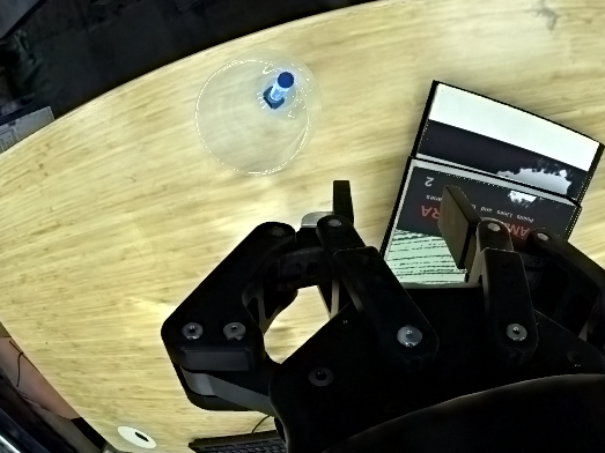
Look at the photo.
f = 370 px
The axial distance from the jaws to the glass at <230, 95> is 5.6 inches.
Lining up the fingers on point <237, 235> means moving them 5.6 inches left and 5.7 inches down.
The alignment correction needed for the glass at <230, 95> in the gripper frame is 4.4 inches left and 1.1 inches up.
